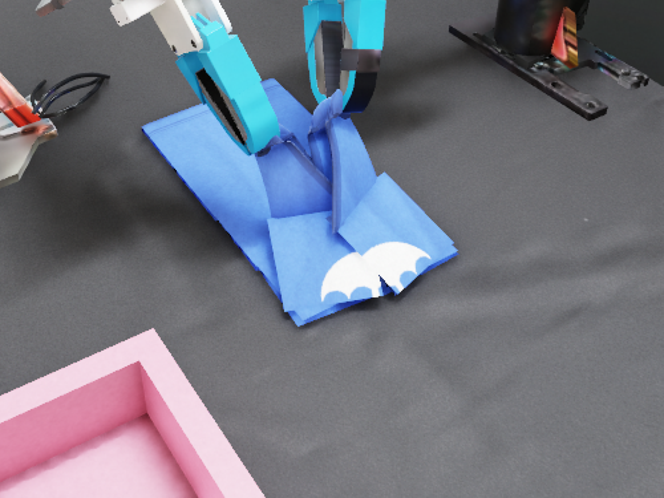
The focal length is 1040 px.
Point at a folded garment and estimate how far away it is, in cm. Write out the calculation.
Pixel: (347, 229)
Endpoints: (233, 240), (363, 143)
Apparent span = sqrt((363 - 233)^2 + (240 - 143)^2) = 162 px
Real span ≈ 14.3 cm
Depth = focal length * real span / apparent span = 1040 * 14.3 / 162 = 91.8 cm
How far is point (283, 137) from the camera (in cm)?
87.4
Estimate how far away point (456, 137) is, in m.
1.026
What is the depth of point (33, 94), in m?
1.078
